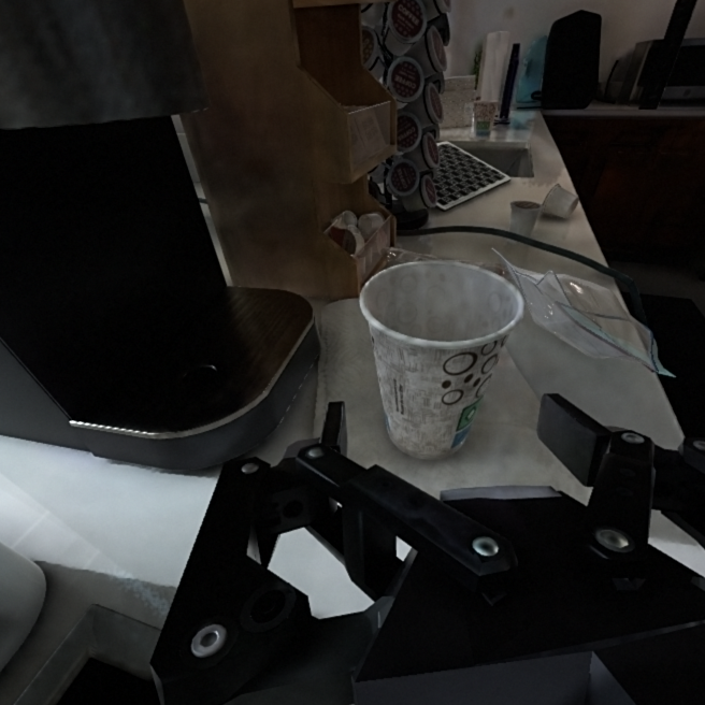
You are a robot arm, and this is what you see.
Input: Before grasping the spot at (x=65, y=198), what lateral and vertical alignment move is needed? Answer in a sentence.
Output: The in-plane displacement between the gripper axis and the spot at (x=65, y=198) amounts to 21.5cm left and 9.9cm up.
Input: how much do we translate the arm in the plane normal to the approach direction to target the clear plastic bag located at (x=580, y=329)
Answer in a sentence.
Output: Depth aside, aligning with the clear plastic bag located at (x=580, y=329) needs a move of 13.0cm right and 1.3cm up.
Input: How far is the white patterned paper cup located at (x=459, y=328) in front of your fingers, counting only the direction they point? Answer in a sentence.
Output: Counting only the direction the gripper points, the white patterned paper cup located at (x=459, y=328) is ahead of the jaw tips by 8.5cm.
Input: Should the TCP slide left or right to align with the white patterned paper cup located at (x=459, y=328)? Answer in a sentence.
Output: To line up with the white patterned paper cup located at (x=459, y=328), the gripper must shift right.
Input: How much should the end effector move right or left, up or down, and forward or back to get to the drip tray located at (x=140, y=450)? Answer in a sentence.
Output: Relative to the gripper's fingertips, the drip tray located at (x=140, y=450) is positioned 18.6cm left, 5.9cm down and 6.7cm forward.
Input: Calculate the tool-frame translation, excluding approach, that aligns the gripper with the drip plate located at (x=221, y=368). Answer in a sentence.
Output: In the gripper's frame, pointing the fingers straight at the drip plate located at (x=221, y=368) calls for a shift of 14.4cm left and 1.9cm down.
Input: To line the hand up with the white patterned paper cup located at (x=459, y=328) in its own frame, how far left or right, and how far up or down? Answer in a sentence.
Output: Aligning the claw with the white patterned paper cup located at (x=459, y=328) in the end effector's frame takes 3.4cm right and 1.8cm up.
